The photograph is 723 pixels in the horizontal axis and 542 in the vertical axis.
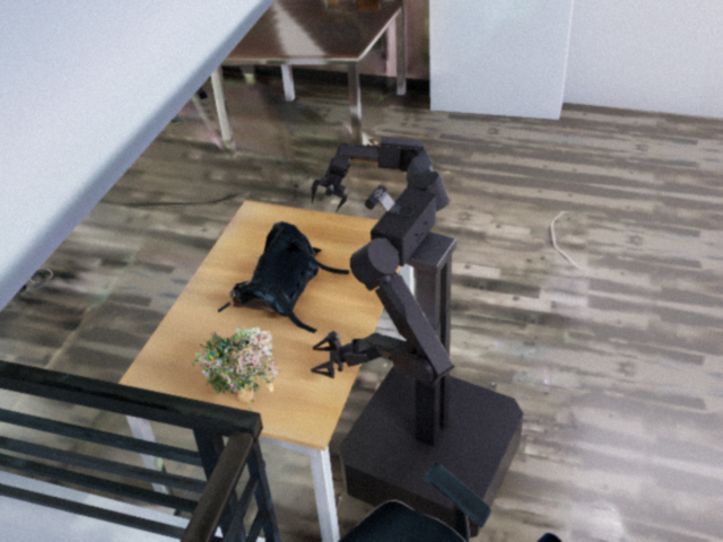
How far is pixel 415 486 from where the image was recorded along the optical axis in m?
3.023

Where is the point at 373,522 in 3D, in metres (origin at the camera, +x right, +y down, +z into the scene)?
(0.040, 0.853, 2.687)

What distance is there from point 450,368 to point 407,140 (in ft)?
3.307

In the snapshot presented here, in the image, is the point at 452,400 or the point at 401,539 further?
the point at 452,400

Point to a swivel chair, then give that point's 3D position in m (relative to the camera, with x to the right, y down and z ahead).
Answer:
[381, 524], at (0.067, 0.859, 2.684)

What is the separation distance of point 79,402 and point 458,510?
1.258 metres

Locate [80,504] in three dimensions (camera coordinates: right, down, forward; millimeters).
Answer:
(-1062, 883, 2997)

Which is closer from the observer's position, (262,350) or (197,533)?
(197,533)

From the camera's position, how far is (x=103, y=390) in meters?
2.432

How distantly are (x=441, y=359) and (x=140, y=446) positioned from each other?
100.9 cm

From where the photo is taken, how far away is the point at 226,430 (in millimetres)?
2339

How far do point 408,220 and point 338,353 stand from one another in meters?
0.509

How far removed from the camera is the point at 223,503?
7.054 feet

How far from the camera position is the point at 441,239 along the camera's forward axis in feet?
8.640

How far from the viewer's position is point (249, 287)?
2.903 m

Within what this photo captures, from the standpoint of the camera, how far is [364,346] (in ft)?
8.678

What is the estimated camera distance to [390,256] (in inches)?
96.90

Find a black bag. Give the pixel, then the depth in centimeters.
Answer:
[284, 245], 309.3 centimeters

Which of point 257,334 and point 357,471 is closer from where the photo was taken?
point 257,334
